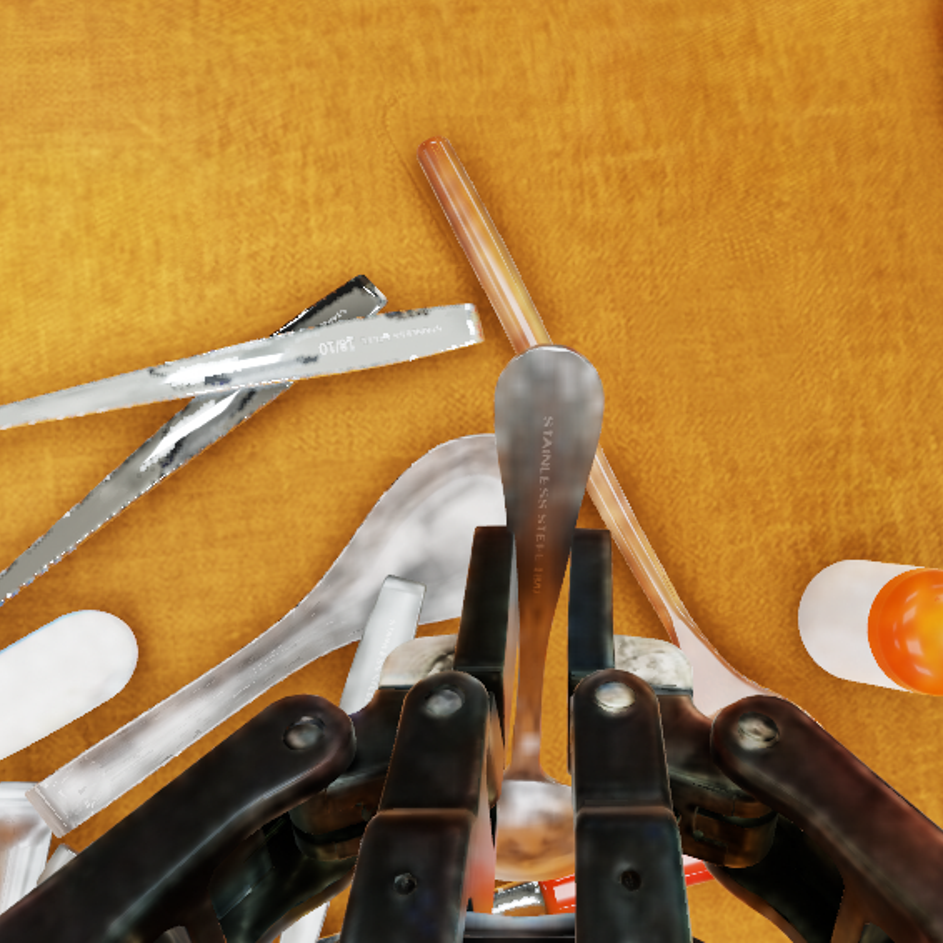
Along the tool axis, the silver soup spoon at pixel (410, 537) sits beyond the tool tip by 2.7 inches.
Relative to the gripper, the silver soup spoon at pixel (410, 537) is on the left.
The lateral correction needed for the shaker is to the right.
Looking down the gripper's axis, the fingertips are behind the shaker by 1.4 inches.
